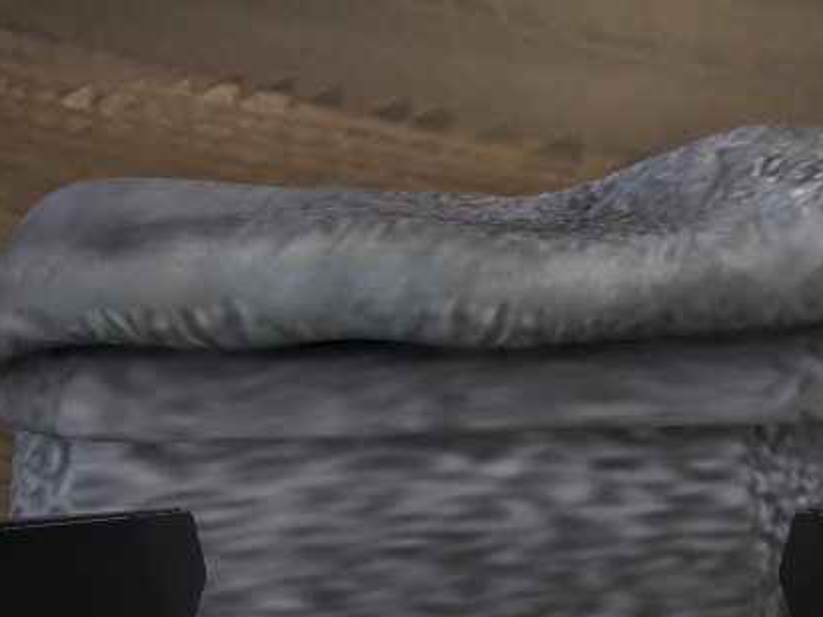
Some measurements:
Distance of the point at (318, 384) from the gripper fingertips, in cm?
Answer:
Distance is 4.5 centimetres.
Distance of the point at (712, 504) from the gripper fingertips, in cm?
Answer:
Distance is 4.4 centimetres.
